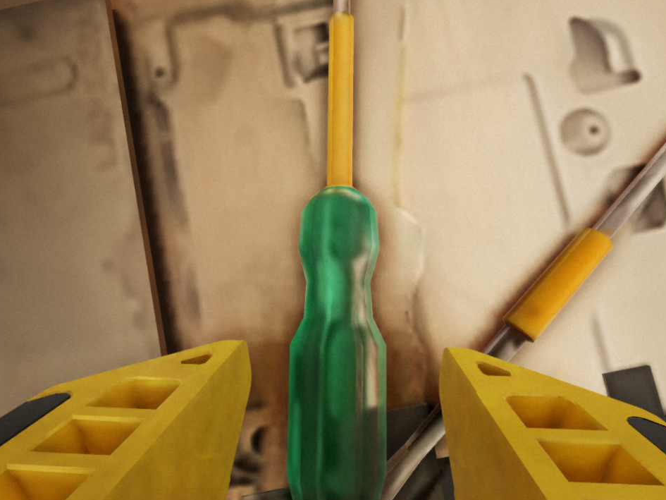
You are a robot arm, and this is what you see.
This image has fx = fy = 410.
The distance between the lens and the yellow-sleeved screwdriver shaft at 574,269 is 11.1 cm.
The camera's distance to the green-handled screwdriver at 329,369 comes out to 9.6 cm.
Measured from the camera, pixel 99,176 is 12.2 cm away.
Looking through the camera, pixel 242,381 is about 9.2 cm away.
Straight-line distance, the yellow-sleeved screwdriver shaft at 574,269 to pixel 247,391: 9.2 cm.
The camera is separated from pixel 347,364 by 9.7 cm.
